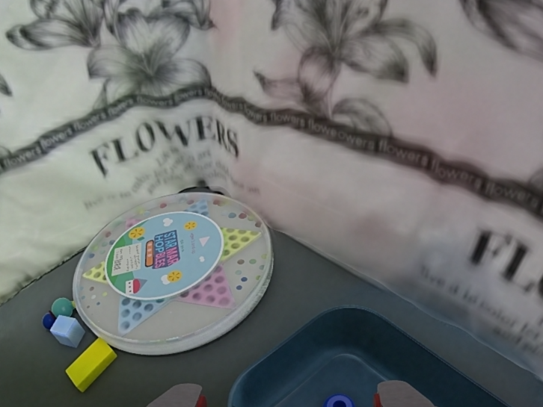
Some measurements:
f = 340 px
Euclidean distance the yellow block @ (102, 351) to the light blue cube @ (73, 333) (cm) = 4.8
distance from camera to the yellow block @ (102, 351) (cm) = 30.5
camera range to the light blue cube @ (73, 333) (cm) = 32.0
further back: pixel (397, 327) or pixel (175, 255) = pixel (175, 255)
